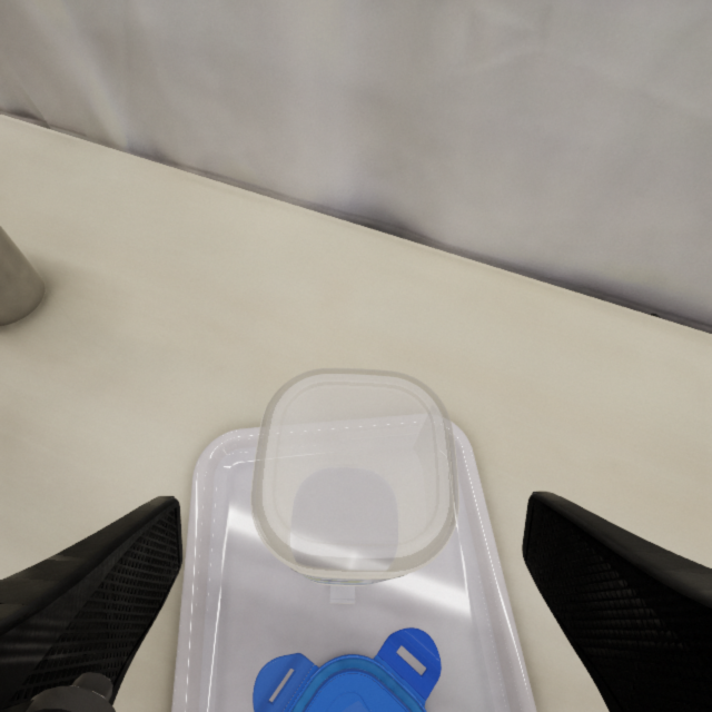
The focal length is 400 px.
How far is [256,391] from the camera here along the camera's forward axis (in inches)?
12.20

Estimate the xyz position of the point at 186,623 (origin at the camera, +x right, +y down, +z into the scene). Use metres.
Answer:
(-0.096, 0.152, 0.226)

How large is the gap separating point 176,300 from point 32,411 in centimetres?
13.2

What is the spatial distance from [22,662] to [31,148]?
21.88 inches

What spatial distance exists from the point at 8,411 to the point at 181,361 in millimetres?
125

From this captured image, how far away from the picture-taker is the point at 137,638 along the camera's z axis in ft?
0.305

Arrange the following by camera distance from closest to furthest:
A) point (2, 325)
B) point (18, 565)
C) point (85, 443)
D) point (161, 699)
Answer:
point (161, 699), point (18, 565), point (85, 443), point (2, 325)

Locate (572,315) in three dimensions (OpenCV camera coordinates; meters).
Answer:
(0.195, -0.037, 0.359)

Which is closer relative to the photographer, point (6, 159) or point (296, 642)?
point (296, 642)

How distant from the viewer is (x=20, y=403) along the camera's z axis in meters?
0.297

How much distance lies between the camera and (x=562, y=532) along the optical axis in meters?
0.098

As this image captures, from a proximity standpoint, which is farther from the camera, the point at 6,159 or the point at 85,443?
the point at 6,159

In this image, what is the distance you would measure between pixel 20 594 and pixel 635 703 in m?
0.111

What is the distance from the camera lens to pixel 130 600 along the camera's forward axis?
0.293 ft

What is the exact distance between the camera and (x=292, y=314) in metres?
0.346

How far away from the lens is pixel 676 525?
276mm

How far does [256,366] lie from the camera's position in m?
0.320
